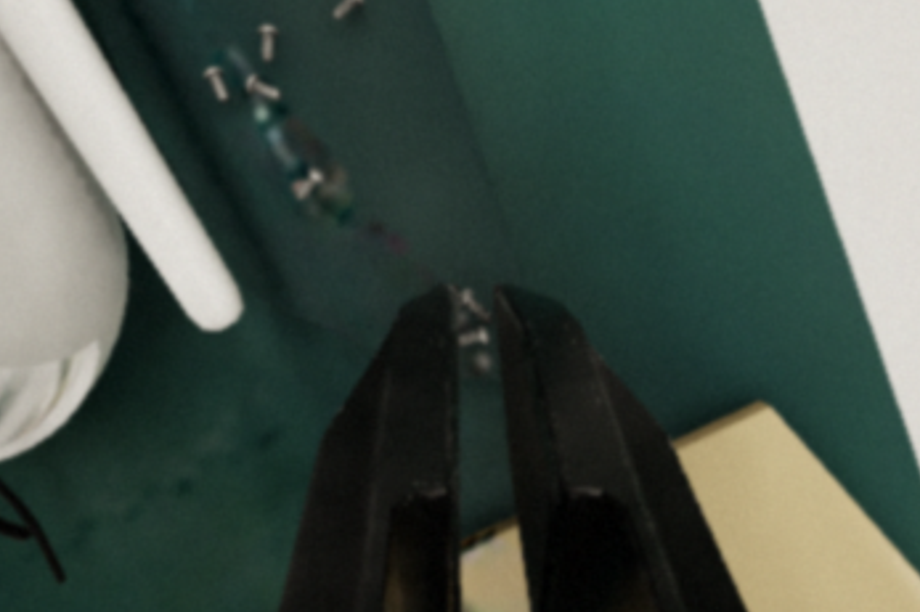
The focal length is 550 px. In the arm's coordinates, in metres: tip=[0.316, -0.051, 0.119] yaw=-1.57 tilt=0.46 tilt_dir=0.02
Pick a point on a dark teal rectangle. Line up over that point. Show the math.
Dark teal rectangle: at (404, 170)
Where the gripper would land: (472, 281)
Offset right in the picture ~ -0.015 m
Offset up in the picture ~ 0.026 m
Picture right, in the arm's axes = (cos(yaw), sin(yaw)) = (cos(-1.57), sin(-1.57)) = (0.001, -1.000)
Picture up, in the arm's axes = (-sin(yaw), cos(yaw)) = (1.000, 0.001)
Move = offset right * picture right + offset up * picture up = -0.015 * (0.001, -1.000) + 0.026 * (1.000, 0.001) = (0.026, 0.015) m
New position = tip + move = (0.316, -0.051) + (0.026, 0.015) = (0.342, -0.036) m
Length of the move = sqrt(0.026**2 + 0.015**2) = 0.030 m
Lined up before the move (within 0.02 m)? 0.030 >= 0.02, so no
